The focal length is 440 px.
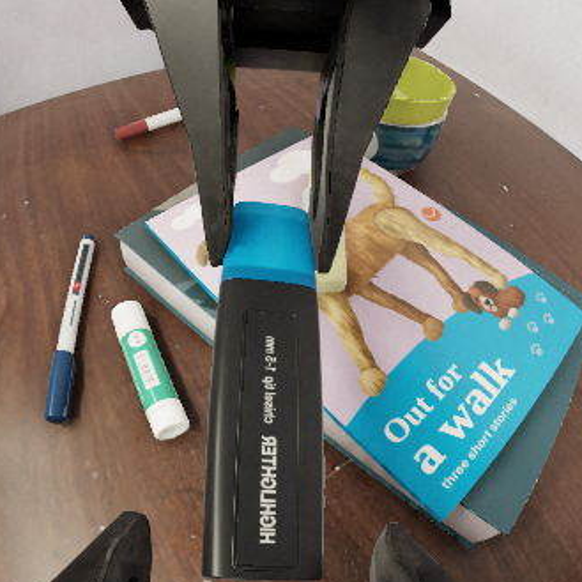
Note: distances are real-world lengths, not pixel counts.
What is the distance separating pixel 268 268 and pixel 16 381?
0.200 m

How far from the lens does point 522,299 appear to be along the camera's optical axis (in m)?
0.230

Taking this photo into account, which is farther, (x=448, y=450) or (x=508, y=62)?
(x=508, y=62)

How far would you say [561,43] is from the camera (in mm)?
435

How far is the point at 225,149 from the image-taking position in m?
0.107

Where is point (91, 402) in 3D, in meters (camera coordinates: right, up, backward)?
(-0.111, -0.063, -0.226)

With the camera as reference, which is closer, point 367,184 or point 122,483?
point 122,483

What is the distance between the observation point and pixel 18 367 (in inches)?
9.14

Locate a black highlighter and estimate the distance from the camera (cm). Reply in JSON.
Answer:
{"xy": [250, 409], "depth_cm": 9.4}

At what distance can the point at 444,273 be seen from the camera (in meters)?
0.241

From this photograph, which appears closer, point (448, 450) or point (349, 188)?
point (349, 188)

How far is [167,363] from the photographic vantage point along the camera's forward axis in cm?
24.6

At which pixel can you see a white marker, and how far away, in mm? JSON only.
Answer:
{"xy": [75, 310], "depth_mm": 250}

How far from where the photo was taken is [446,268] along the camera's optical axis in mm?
243

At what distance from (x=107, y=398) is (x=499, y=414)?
20.5 cm

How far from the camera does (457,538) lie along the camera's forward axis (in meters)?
0.193

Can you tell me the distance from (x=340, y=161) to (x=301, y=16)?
55 mm

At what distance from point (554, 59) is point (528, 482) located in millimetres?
535

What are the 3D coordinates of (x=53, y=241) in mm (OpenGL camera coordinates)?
(-177, 36, -297)
